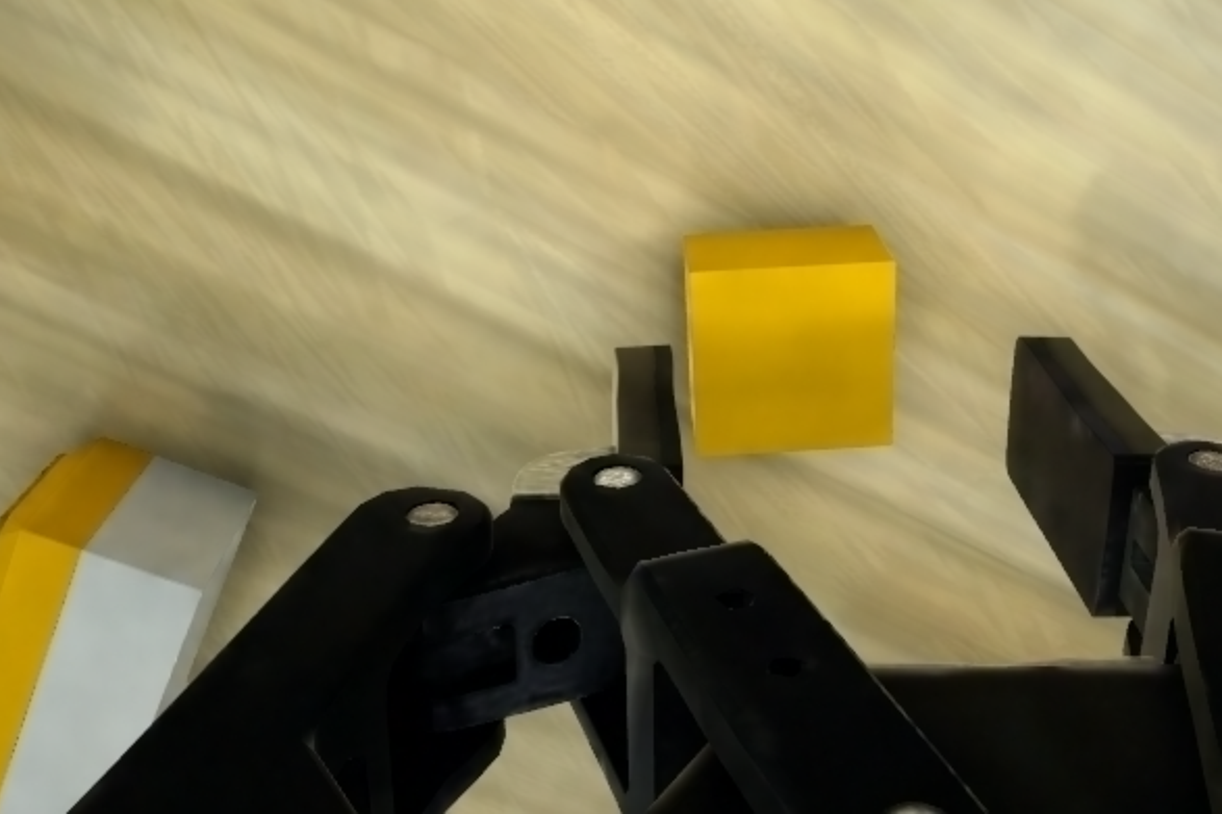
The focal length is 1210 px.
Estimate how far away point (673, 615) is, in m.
0.093
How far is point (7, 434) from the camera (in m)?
0.217
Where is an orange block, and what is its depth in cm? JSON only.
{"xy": [808, 382], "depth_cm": 19.3}
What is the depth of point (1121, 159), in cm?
20.8
